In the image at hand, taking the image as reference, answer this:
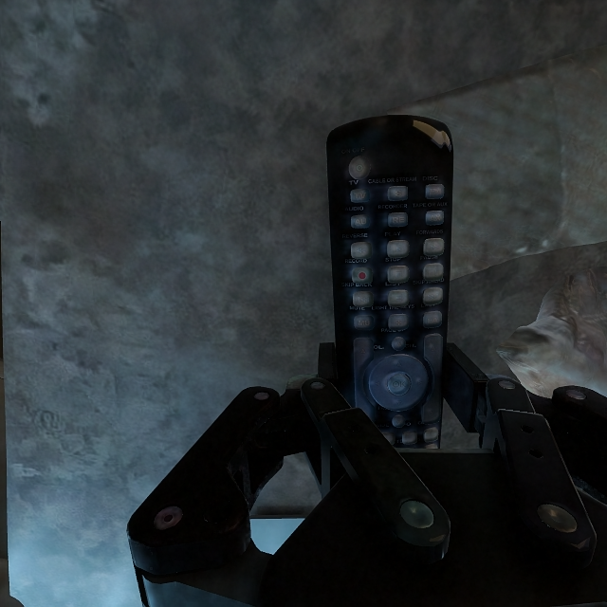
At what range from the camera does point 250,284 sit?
18.7 centimetres

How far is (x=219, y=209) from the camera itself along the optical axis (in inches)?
6.91

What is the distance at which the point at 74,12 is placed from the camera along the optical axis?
0.497ft

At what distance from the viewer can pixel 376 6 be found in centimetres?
15.0

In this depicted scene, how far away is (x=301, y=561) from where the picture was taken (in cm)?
6.4

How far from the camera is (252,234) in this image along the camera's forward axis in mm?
179

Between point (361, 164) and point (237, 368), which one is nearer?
point (361, 164)

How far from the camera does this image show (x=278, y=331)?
19.5 cm

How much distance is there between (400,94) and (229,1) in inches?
3.26

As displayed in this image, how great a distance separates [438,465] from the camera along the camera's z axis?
3.40 inches

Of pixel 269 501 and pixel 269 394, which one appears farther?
pixel 269 501

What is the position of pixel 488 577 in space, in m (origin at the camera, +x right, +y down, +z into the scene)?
(0.032, 0.047, 0.061)

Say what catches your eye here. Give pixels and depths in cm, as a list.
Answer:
- black remote control [383,356]: 14.5 cm

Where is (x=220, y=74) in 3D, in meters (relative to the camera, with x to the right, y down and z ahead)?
(-0.037, -0.102, 0.158)

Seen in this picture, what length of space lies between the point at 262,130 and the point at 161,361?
0.134 metres

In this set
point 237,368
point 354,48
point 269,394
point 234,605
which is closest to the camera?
point 234,605

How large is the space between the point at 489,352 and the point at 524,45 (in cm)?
14.7

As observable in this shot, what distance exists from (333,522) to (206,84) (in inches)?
6.89
